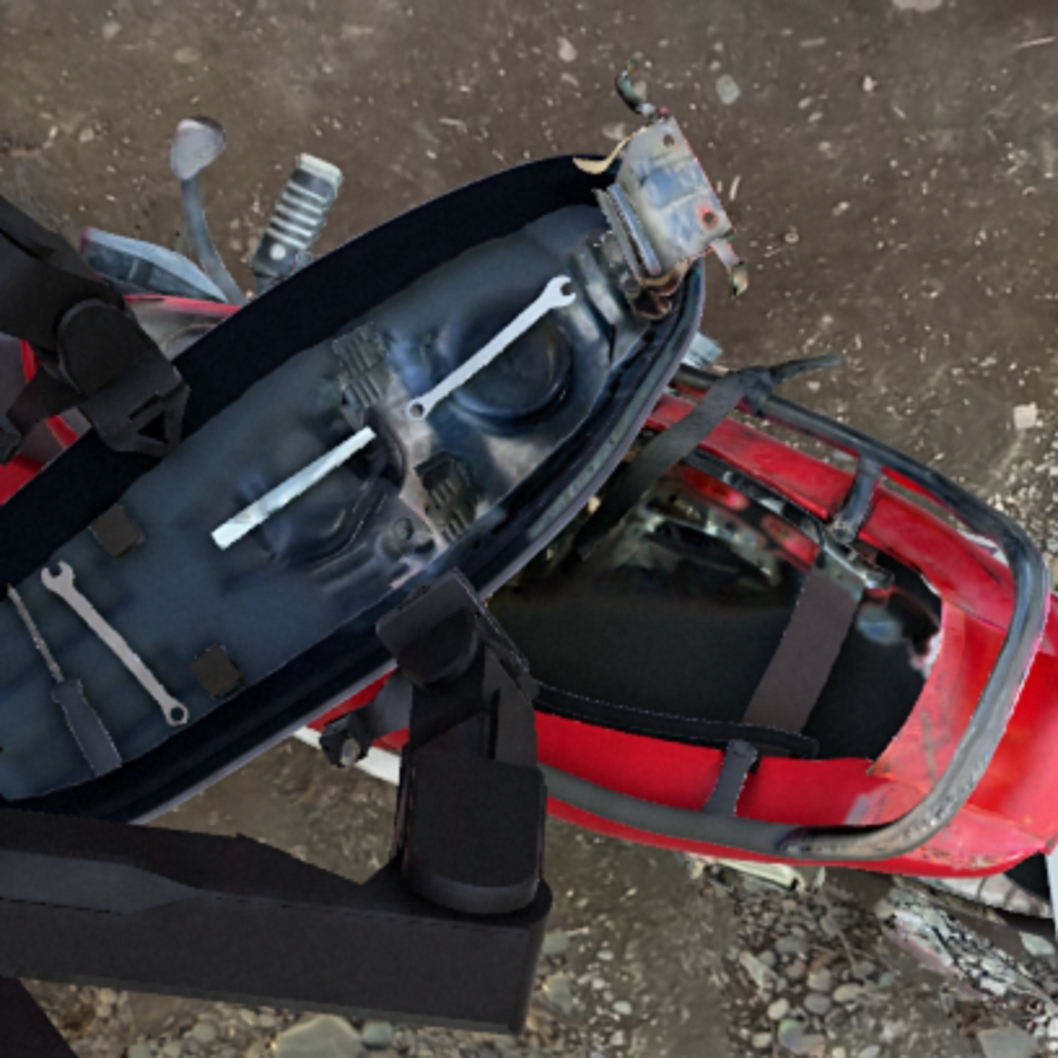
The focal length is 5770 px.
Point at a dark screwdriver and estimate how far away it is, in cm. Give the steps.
Location: (81, 711)
Opposite edges: (7, 586), (112, 772)
Apparent size = sqrt((112 - 7)**2 + (772 - 586)**2) = 214 px
Actual size ~ 15.0 cm
Distance = focal length * actual size / apparent size = 5770 * 15.0 / 214 = 404.4 cm
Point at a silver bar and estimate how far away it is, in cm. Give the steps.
Location: (263, 504)
Opposite edges: (216, 541), (372, 430)
Apparent size = sqrt((372 - 216)**2 + (541 - 430)**2) = 191 px
Actual size ~ 13.4 cm
Distance = focal length * actual size / apparent size = 5770 * 13.4 / 191 = 404.8 cm
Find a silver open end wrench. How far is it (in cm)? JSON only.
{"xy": [553, 302], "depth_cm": 395.9}
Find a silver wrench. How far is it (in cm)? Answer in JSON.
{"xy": [63, 589], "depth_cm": 397.5}
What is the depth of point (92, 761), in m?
3.95
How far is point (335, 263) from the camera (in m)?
3.95
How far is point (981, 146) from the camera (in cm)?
492.3
